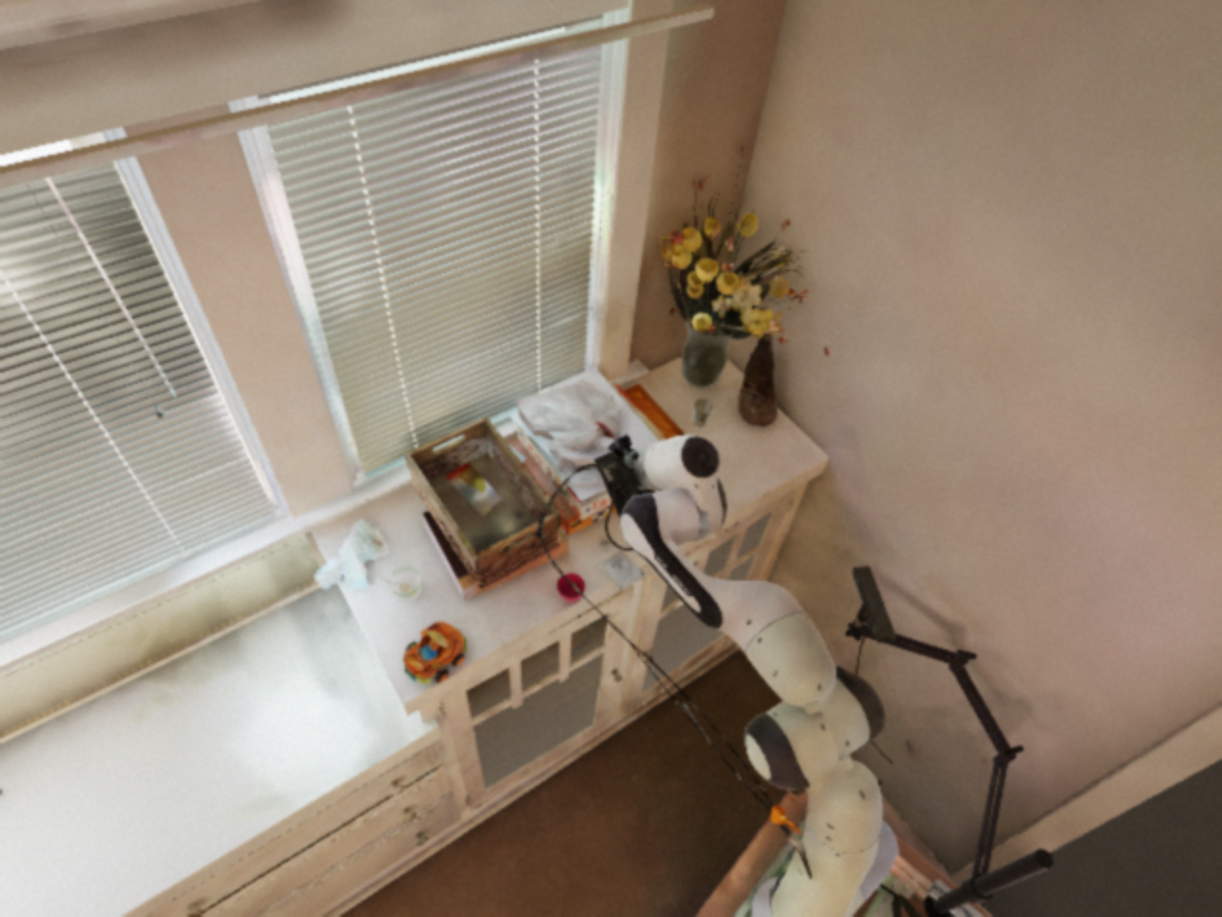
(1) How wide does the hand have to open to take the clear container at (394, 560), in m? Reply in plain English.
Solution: Measured across, the clear container at (394, 560) comes to 0.11m.
